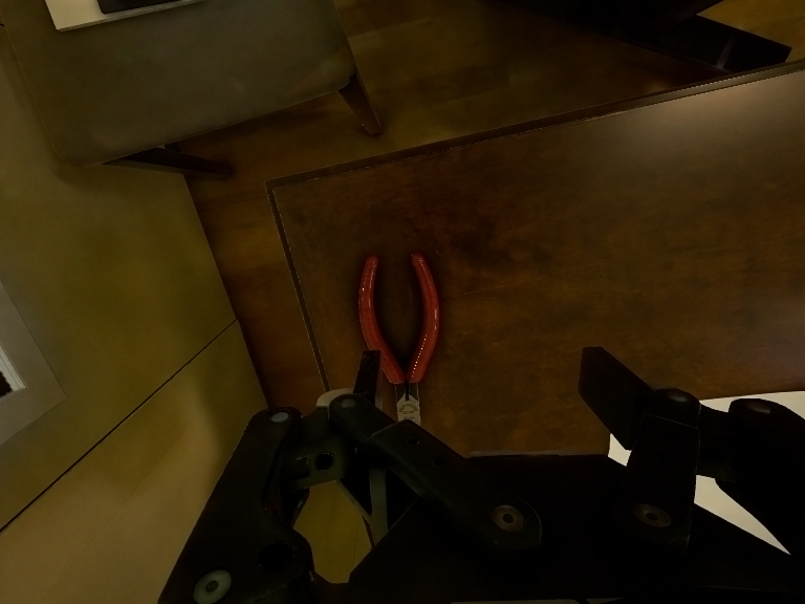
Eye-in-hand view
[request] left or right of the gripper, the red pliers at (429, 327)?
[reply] left
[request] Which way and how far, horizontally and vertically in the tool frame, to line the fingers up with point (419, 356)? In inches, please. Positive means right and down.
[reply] (-0.8, 1.2)
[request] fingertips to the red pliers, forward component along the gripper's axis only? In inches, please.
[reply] 2.7
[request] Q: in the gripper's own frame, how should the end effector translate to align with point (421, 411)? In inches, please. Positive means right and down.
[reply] (-0.7, 3.0)
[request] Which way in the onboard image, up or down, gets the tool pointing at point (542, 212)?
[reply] up
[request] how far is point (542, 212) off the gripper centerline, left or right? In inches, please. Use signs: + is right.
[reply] 2.0
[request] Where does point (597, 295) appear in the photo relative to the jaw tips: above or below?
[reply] above
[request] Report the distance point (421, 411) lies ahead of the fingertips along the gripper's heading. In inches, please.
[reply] 3.1
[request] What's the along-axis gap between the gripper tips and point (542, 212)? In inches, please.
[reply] 3.1
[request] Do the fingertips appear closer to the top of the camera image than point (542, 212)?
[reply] no
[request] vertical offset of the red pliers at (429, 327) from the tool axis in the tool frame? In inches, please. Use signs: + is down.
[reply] 0.4
